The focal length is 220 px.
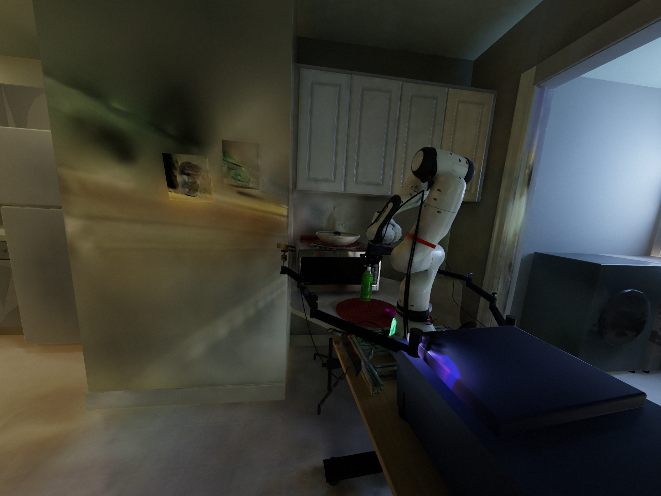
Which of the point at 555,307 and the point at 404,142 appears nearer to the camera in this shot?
the point at 404,142

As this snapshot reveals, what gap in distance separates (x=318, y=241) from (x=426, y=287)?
3.473 ft

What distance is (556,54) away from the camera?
3.959 ft

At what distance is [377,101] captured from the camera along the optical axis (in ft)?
4.88

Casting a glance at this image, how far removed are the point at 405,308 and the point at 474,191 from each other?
1.43 m

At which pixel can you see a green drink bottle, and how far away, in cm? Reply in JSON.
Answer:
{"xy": [368, 277], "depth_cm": 127.9}

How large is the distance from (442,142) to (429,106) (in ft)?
0.83

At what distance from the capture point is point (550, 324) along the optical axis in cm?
201.7

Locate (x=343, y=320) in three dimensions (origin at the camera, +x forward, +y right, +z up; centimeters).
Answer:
(68.9, 4.1, -22.4)

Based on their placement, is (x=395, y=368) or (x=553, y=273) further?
(x=553, y=273)

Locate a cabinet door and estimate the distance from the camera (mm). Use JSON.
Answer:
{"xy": [317, 109], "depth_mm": 1454}

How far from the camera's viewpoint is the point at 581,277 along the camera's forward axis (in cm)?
180.8

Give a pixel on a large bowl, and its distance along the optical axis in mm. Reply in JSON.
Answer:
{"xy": [333, 240], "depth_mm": 1547}

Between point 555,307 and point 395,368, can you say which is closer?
point 395,368

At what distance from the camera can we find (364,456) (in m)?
1.08

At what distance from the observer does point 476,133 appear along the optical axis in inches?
62.91

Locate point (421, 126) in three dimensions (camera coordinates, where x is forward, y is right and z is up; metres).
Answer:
(1.556, 0.635, 0.843)

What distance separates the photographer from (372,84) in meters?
1.46

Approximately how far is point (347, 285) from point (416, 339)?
0.96 metres

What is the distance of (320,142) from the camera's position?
1.49 meters
